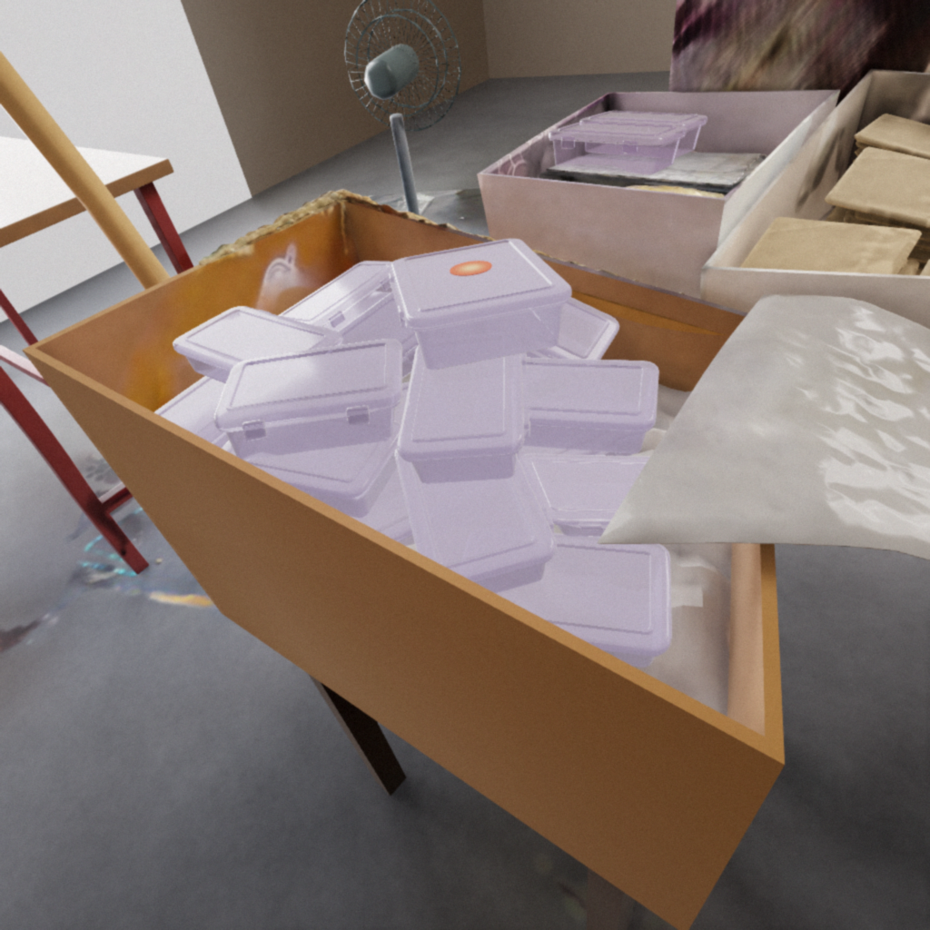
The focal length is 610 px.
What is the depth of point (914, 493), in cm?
25.4
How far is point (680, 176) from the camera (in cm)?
52.9
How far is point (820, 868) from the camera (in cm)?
78.1
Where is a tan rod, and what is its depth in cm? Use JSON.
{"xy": [135, 251], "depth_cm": 85.5}
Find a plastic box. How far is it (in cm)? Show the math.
Position in the image: (256, 390)
Edges: (214, 413), (402, 387)
Apparent size = √((402 − 214)² + (413 − 387)²) = 190 px
Actual size ≈ 11.0 cm
Distance = focal length × actual size / apparent size = 610 × 11.0 / 190 = 35.3 cm
